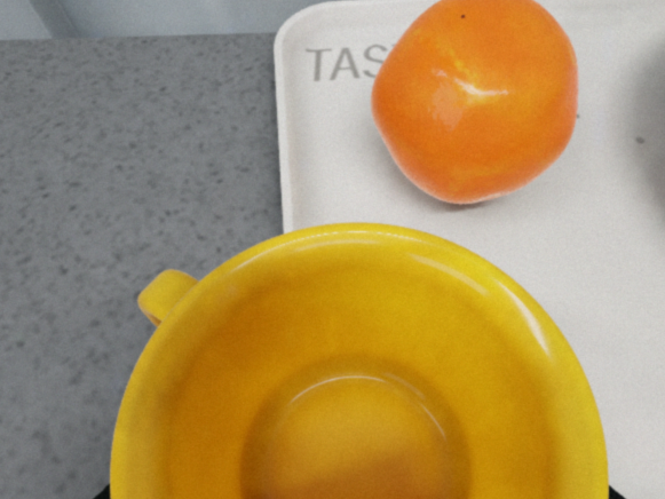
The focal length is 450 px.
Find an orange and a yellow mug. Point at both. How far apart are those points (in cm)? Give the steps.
Orange: pixel (452, 92), depth ~ 14.4 cm
Yellow mug: pixel (350, 437), depth ~ 13.5 cm
Offset in the image plane ~ 11.3 cm
Depth offset = 14.4 - 13.5 = 0.9 cm
Distance = sqrt(offset in the image plane**2 + depth offset**2) = sqrt(11.3**2 + 0.9**2) = 11.3 cm
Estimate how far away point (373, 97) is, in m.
0.17
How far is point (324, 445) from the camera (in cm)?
13.4
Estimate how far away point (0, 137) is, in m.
0.22
